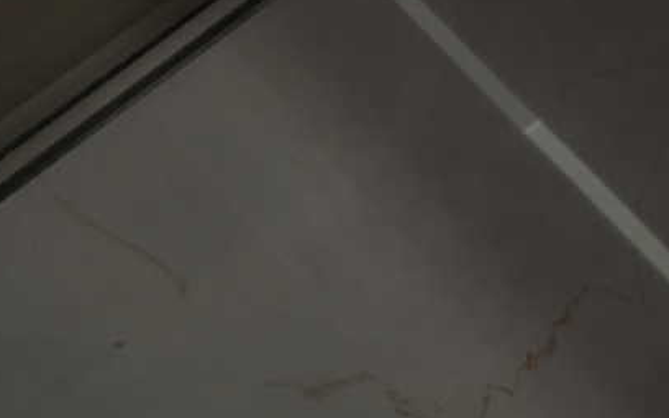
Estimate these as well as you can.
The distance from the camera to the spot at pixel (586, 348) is 26.5 cm.
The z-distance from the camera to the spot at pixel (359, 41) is 29.8 cm.
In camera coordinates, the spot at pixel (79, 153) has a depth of 28.4 cm.
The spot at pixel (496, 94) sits 29.2 cm from the camera.
